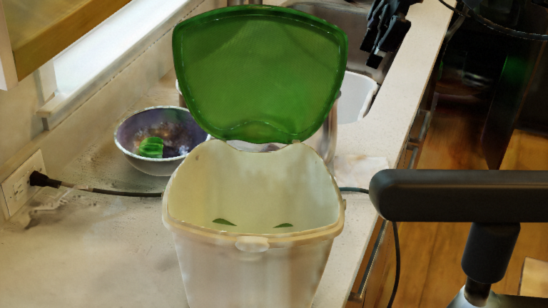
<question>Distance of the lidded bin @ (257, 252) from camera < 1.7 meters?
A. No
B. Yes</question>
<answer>B</answer>
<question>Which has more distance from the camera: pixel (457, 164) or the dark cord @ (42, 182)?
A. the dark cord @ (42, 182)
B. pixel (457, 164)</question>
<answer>B</answer>
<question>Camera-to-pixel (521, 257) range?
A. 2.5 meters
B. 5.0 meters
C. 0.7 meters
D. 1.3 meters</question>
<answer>A</answer>
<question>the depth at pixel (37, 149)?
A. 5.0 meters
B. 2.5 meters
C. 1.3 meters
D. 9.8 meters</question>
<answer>C</answer>
